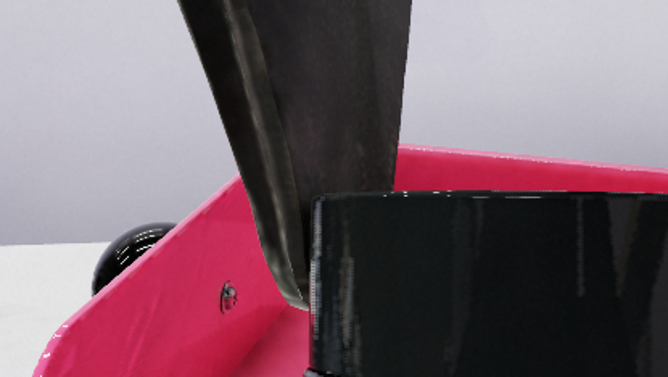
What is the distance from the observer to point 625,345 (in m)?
0.11

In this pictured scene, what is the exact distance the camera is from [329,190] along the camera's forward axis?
0.14 metres

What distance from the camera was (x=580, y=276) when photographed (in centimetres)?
11.2

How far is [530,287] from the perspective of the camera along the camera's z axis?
11.2 centimetres

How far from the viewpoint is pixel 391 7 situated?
0.16 metres

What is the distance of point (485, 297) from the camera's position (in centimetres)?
11.3

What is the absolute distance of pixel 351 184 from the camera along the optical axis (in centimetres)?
15.0

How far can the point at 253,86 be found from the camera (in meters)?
0.14

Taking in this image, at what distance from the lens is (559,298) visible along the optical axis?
0.11m

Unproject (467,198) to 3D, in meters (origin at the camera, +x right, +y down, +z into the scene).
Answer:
(0.011, 0.001, 0.114)

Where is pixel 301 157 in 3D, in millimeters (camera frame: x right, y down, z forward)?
(-3, -3, 139)
